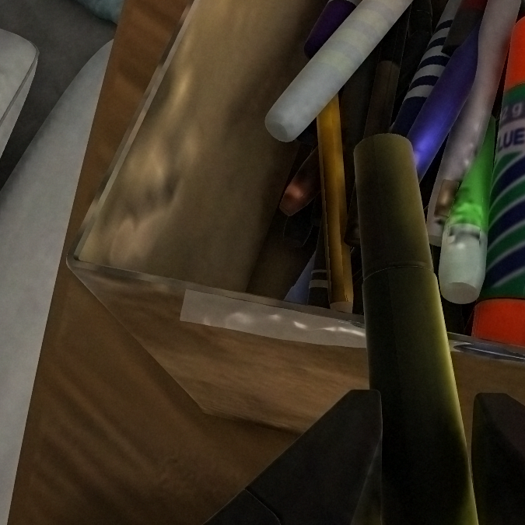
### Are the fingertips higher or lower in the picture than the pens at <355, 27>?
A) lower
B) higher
A)

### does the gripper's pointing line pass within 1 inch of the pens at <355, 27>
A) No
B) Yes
A)

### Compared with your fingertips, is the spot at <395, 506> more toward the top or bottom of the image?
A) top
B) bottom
B)

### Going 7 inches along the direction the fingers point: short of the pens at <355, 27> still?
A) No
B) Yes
A)

